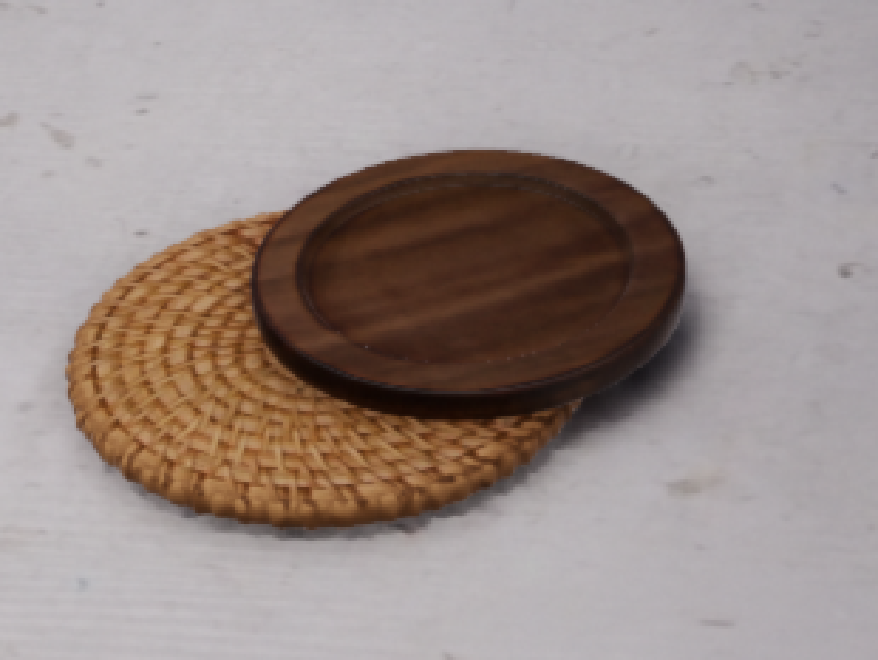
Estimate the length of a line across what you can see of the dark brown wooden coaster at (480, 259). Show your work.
Actual span: about 9.0 cm
Edge pixels: (249, 286), (684, 286)
Apparent span = 684 - 249 = 435 px
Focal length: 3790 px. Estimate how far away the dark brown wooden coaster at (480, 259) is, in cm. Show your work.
Distance from the camera = focal length * actual span / apparent span = 3790 * 9.0 / 435 = 78.4 cm
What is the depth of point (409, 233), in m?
0.809
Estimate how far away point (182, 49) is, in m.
0.902
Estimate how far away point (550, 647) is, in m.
0.717
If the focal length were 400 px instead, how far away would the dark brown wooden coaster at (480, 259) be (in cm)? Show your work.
Distance from the camera = focal length * actual span / apparent span = 400 * 9.0 / 435 = 8.3 cm
